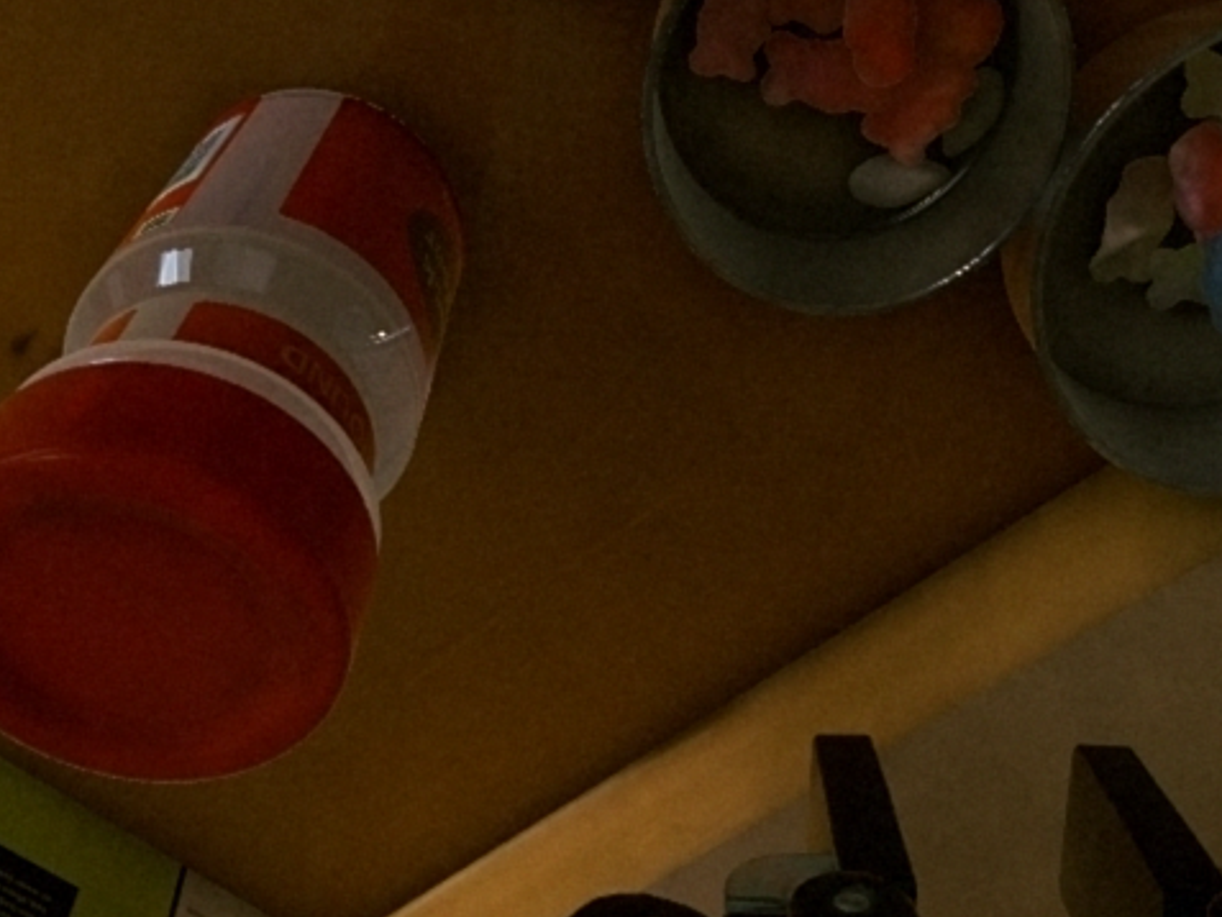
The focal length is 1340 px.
What width must the gripper clear to close on the jelly sweet located at (1141, 198) (millimetres)? Reply in plain English. Measured across, the jelly sweet located at (1141, 198) comes to 13 mm.
Compute the real length of the jelly sweet located at (1141, 198). Use millimetres. Reply in plain English. Lengthwise, the jelly sweet located at (1141, 198) comes in at around 23 mm.
Camera distance of the red jelly sweet located at (951, 78) (millimetres)? Reply in plain English. The depth at the red jelly sweet located at (951, 78) is 240 mm.
